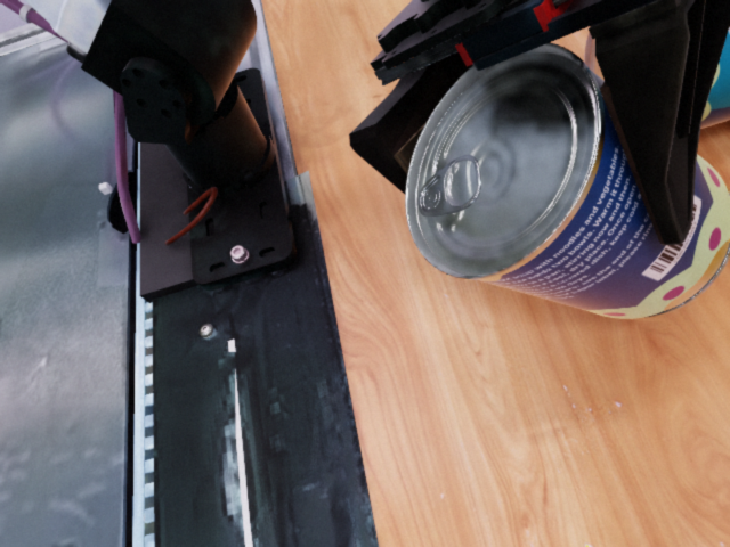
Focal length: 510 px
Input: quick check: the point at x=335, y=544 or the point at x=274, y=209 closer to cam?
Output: The point at x=335, y=544
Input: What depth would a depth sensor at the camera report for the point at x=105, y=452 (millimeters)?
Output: Roughly 305 mm
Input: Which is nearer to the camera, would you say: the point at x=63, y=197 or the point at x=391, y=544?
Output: The point at x=391, y=544
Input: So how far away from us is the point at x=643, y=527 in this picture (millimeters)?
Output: Roughly 238 mm
